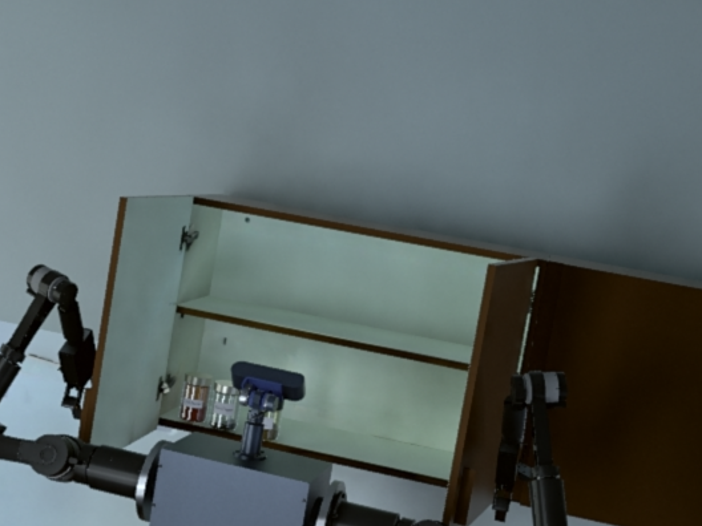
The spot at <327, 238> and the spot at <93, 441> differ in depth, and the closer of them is the spot at <93, 441>.
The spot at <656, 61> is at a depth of 10.1 feet.
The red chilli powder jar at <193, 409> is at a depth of 10.1 feet.
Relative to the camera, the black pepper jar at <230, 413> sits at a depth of 10.1 feet.
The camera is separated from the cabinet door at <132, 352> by 9.2 feet.
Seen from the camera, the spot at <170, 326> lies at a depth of 10.0 feet.
